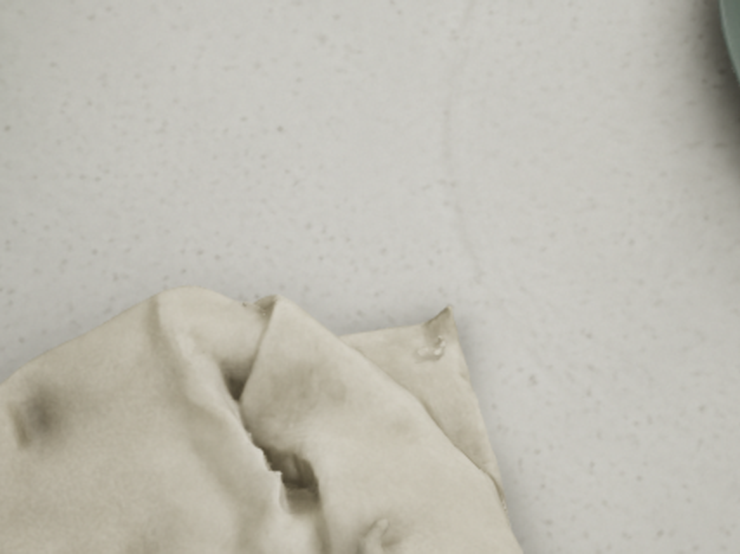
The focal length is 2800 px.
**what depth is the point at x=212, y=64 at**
100.8 cm.

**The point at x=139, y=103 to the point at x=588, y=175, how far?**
16.8 cm.

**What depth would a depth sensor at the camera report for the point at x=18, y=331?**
97.8 cm.

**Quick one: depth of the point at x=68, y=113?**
101.2 cm.

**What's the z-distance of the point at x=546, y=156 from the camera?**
96.3 cm.

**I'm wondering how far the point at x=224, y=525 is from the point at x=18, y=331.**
12.7 cm.

